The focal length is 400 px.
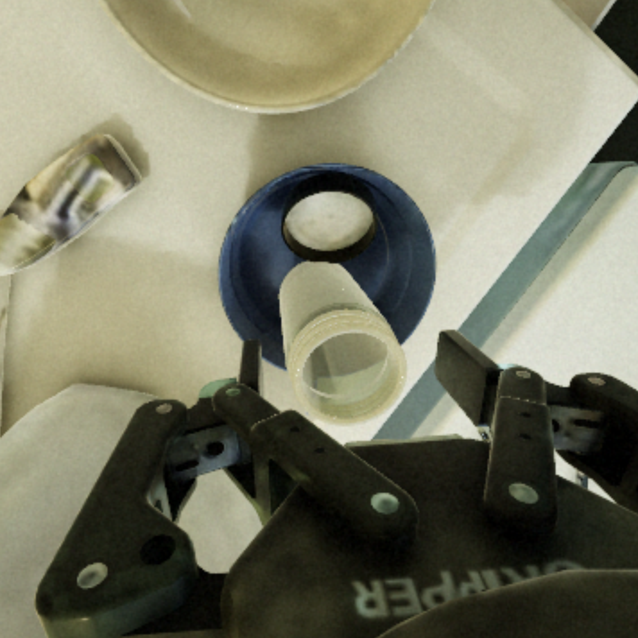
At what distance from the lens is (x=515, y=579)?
0.215 feet

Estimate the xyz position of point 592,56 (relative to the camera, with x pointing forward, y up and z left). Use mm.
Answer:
(226, 138, -142)

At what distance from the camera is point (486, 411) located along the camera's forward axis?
0.135 meters

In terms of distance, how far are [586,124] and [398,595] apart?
26.9cm

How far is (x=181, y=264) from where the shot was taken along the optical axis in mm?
236

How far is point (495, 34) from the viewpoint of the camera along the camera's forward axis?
217 mm

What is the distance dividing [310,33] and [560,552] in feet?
0.736

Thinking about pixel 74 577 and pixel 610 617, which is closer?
pixel 610 617

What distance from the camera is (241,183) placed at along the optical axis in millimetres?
226

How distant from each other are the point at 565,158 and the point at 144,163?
0.237 metres

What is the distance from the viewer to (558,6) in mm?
217

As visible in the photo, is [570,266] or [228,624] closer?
[228,624]

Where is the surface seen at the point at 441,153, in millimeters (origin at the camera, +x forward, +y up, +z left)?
(235, 92, -67)

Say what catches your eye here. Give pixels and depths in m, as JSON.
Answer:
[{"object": "jar lid", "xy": [348, 210], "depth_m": 0.213}, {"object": "translucent jar", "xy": [337, 318], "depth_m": 0.154}]

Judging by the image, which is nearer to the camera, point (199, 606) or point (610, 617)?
point (610, 617)

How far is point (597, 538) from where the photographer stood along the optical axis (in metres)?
0.073

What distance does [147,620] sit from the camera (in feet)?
0.206

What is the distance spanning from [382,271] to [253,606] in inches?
8.24
